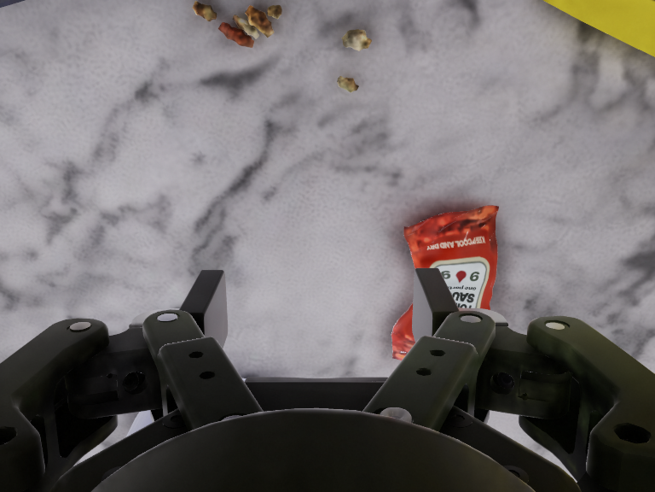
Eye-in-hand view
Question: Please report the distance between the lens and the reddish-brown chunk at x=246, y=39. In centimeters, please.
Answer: 22 cm

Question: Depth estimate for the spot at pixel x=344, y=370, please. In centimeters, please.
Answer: 28 cm

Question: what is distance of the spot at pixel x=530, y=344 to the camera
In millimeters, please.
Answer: 155 mm

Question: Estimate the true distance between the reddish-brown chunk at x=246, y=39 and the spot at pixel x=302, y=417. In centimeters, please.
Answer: 17 cm

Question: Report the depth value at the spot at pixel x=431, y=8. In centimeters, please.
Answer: 22 cm

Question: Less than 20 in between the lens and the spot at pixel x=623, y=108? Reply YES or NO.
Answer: YES

